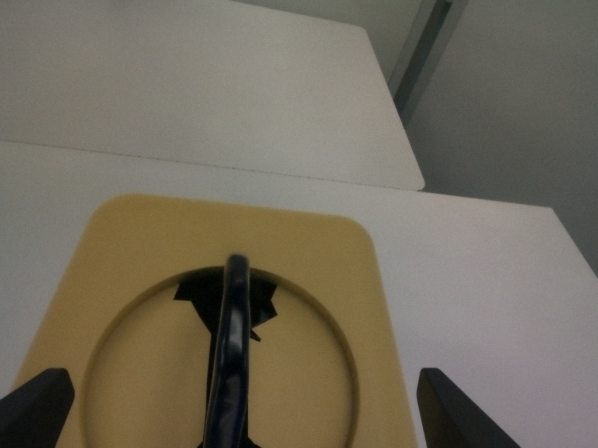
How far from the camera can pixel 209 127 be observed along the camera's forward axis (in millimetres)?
555

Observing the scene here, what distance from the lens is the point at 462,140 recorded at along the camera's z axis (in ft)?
3.55

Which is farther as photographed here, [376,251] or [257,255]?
[376,251]

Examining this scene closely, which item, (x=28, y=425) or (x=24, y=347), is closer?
(x=28, y=425)

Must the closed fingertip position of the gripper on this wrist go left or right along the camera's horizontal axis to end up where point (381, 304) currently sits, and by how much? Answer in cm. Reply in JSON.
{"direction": "right", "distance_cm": 5.9}

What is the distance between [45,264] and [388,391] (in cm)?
34.5

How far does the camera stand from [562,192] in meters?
0.95

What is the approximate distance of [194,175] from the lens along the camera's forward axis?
19.05 inches

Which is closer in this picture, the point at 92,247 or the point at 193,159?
the point at 92,247

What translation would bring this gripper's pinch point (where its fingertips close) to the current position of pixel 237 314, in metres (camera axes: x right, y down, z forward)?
(-0.007, -0.011, 0.029)

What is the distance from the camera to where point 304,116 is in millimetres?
624

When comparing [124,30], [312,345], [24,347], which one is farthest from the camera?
[124,30]

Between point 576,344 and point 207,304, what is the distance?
0.44m

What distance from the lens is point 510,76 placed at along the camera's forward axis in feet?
3.04

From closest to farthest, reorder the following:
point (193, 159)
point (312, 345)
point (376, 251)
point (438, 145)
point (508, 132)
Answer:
1. point (312, 345)
2. point (376, 251)
3. point (193, 159)
4. point (508, 132)
5. point (438, 145)

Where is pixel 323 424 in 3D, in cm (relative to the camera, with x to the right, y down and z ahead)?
(1.1, 8.7, 16.5)

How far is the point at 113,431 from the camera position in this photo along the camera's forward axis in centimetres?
14.8

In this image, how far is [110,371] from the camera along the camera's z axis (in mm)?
161

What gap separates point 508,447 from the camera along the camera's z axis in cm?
6.9

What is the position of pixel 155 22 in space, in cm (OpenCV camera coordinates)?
(-28.2, -39.5, 74.3)

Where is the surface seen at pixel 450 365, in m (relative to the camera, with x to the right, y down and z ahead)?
(0.152, 0.142, 0.381)

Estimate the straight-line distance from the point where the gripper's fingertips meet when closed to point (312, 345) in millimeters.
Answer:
97

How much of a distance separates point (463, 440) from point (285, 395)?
0.365 feet

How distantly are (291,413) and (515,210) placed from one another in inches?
20.86

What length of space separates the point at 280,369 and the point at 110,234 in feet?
0.36

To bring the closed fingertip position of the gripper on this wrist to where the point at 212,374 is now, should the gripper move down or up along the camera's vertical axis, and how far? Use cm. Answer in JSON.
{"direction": "down", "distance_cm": 2.7}

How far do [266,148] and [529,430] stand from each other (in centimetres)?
44.4
